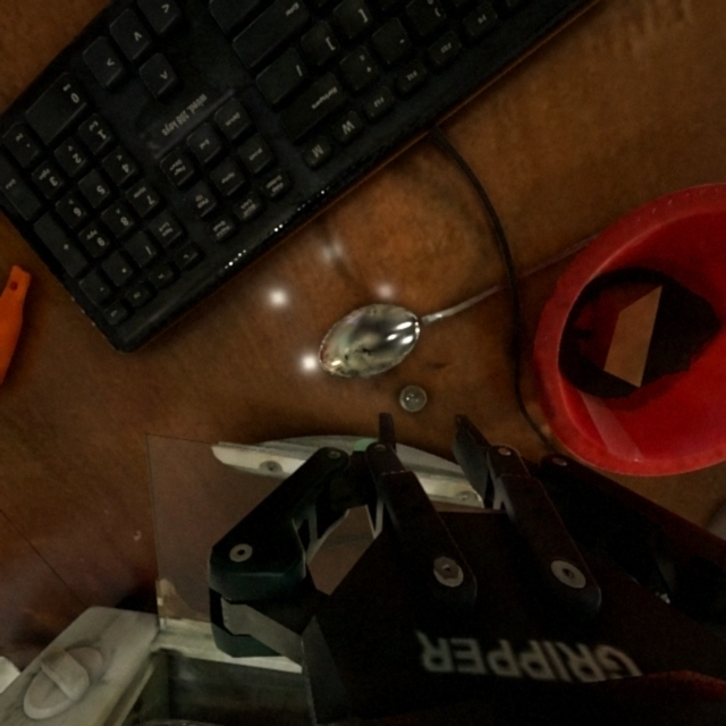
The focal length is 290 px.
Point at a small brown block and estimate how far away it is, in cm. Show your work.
Position in the image: (623, 310)
Edges: (612, 374), (632, 282)
Span in the image = sqrt((632 - 612)^2 + (374 - 282)^2) = 94 px
Physical span ≈ 5.5 cm
Distance = focal length * physical span / span in the image = 290 * 5.5 / 94 = 17.0 cm
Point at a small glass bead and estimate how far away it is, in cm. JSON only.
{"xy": [413, 402], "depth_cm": 19.8}
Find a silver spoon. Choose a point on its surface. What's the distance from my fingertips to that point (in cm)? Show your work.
Where the fingertips would meet: pixel (420, 429), depth ≈ 16.5 cm
Silver spoon: pixel (370, 343), depth ≈ 19.3 cm
Forward = object depth - fingertip depth = 19.3 - 16.5 = 2.8 cm
Right of the fingertips ≈ -2.7 cm
Down from the fingertips ≈ -5.0 cm
Straight-line distance = sqrt(forward^2 + right^2 + down^2) = sqrt(2.8^2 + (-2.7)^2 + (-5.0)^2) = 6.3 cm
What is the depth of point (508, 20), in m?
0.14
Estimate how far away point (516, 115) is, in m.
0.17
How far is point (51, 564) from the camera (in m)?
0.25
